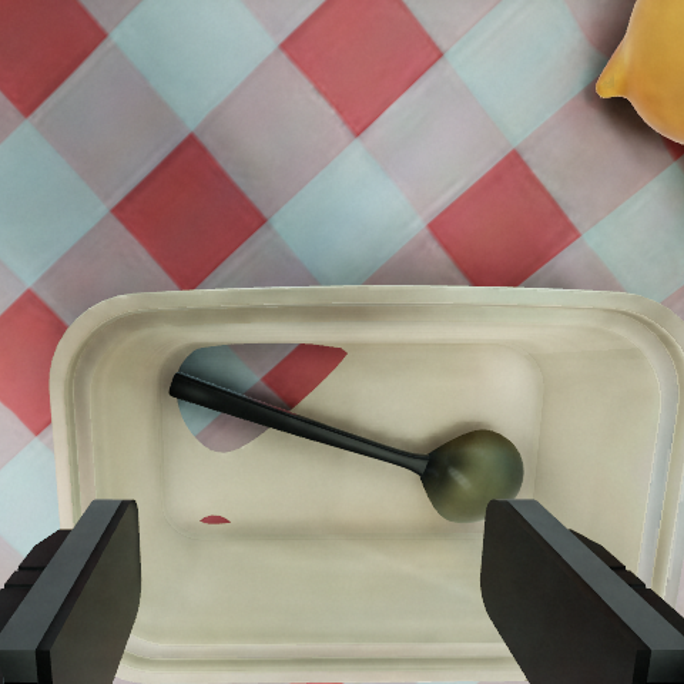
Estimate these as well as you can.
* **the spot at pixel (50, 449) lateral offset from jaws (centimeters; positive means right):** -9.0
* **jaw alignment to the spot at pixel (395, 289) (centimeters; use signs: + is right and up):** [2.6, 4.2]
* **the spoon sideways correction (centimeters; positive means right):** 6.7
* **distance from fingertips to the spot at pixel (576, 485) (centimeters):** 13.1
* **viewer distance to the spoon (centimeters):** 18.4
* **forward gap from the fingertips along the tool axis to the spot at pixel (395, 289) (centimeters):** 5.2
